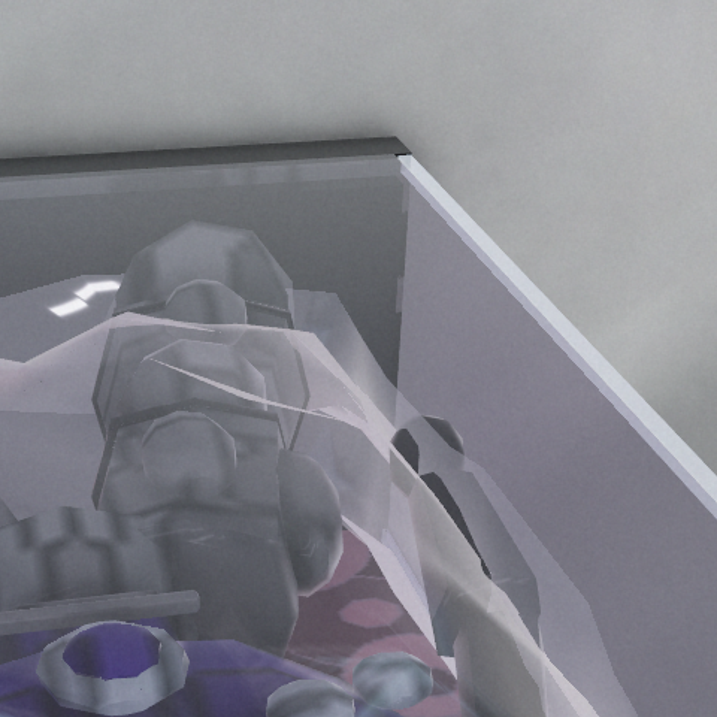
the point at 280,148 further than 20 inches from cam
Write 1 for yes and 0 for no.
0
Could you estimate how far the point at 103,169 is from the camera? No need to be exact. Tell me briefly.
The camera is separated from the point at 103,169 by 0.17 metres.
